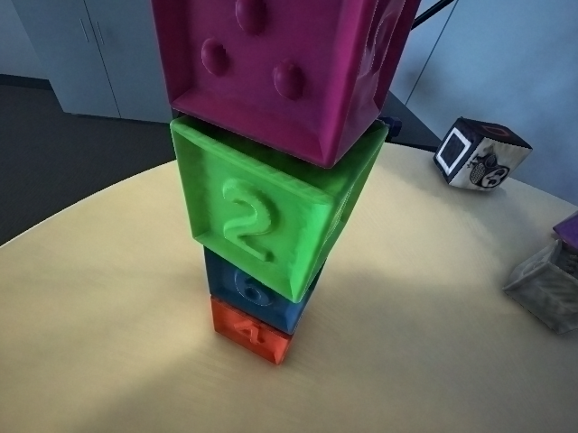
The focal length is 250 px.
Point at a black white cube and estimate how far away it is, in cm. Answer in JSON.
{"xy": [465, 161], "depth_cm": 36.8}
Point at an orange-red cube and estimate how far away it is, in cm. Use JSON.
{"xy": [232, 328], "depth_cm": 17.8}
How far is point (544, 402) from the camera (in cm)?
19.1
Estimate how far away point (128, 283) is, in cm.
20.0
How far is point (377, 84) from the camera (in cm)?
8.6
